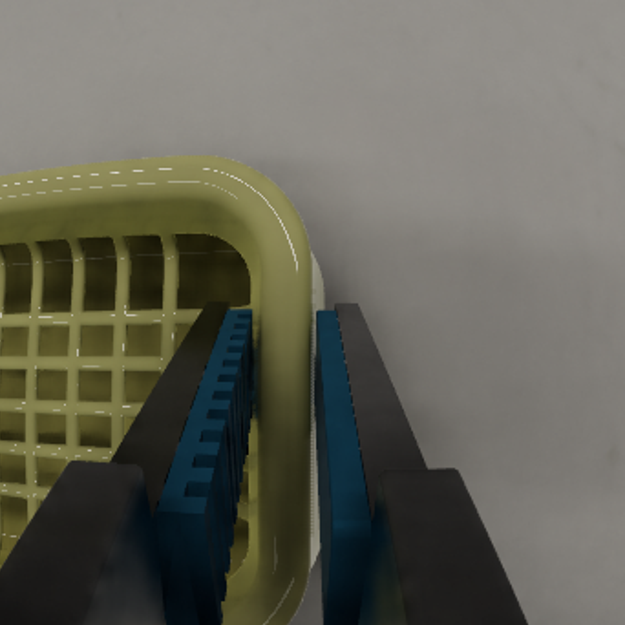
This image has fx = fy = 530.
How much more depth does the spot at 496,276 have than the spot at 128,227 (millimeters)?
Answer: 26 mm
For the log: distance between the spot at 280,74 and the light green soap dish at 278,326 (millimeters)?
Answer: 82 mm
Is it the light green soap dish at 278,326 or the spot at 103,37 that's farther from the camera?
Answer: the spot at 103,37
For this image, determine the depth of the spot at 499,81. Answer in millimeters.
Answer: 126 mm
